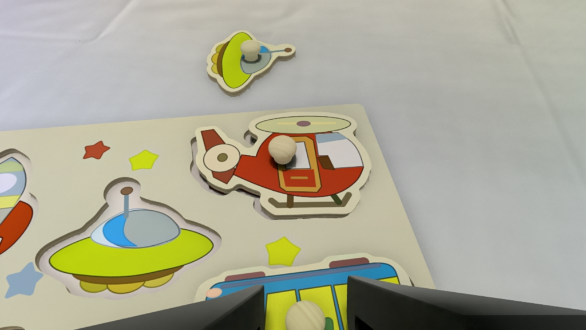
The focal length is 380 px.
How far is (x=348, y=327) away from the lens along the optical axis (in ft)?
0.374

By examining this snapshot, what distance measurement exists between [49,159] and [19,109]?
0.189ft

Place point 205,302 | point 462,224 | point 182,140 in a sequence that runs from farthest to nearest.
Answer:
point 182,140 → point 462,224 → point 205,302

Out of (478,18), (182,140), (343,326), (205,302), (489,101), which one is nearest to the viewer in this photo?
(205,302)

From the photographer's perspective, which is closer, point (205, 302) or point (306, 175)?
point (205, 302)

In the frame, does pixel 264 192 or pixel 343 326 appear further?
pixel 264 192

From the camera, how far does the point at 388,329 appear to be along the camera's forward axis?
0.239 ft

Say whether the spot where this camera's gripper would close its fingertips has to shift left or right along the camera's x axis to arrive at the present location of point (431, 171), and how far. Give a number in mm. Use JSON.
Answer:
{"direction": "right", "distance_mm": 62}

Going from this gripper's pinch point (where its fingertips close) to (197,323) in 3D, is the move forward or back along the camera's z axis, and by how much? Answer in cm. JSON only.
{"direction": "back", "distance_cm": 6.4}

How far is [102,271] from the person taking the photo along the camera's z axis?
0.141 m

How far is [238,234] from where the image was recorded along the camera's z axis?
14.9 cm

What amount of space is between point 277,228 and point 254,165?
33 millimetres

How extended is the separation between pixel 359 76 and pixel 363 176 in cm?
8.7

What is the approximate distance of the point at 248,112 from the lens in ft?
0.648

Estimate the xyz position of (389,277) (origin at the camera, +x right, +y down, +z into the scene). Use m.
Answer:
(0.034, 0.040, 0.134)

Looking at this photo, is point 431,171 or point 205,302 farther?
point 431,171

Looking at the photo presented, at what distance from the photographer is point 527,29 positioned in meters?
0.268

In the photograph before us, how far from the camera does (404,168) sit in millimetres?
180

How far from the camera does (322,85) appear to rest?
0.731 feet

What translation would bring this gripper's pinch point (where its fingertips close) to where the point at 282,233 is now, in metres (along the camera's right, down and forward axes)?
(-0.008, -0.016, 0.030)

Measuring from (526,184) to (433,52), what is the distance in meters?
0.112

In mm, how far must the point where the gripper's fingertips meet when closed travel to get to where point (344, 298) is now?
17

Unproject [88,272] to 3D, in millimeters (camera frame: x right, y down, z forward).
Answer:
(-77, 40, 141)

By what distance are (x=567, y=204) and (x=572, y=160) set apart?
0.099 ft

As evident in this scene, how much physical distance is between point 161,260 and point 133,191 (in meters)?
0.039

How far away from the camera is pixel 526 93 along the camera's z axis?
219mm

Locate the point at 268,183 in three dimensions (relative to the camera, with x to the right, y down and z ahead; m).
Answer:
(-0.011, 0.008, 0.163)
